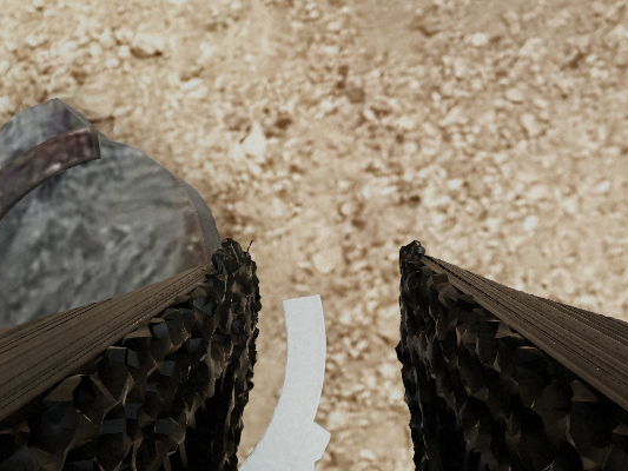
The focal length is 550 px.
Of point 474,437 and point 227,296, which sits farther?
point 227,296

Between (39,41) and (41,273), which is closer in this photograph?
(41,273)

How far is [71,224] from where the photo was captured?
0.149 m

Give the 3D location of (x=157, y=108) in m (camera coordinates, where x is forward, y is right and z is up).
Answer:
(0.175, -0.050, 0.040)

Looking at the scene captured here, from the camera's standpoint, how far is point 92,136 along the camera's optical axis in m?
0.151

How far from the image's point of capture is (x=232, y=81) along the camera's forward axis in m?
0.176

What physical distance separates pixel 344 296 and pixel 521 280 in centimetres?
5.6

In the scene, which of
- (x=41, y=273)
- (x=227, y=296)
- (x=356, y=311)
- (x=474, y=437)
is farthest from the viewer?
(x=356, y=311)

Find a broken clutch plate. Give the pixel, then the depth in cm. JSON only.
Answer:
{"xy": [305, 349], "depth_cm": 12.5}

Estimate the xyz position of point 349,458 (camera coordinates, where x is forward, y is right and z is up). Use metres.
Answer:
(0.166, 0.011, -0.068)

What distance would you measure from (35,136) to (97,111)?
0.023 metres

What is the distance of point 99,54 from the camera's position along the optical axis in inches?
6.95

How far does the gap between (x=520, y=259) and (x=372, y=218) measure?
0.157 feet

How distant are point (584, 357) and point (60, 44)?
7.23 inches

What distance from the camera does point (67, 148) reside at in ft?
0.494

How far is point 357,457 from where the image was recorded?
0.166 meters

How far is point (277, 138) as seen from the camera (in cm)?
17.3

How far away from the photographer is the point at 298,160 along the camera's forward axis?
6.82 inches
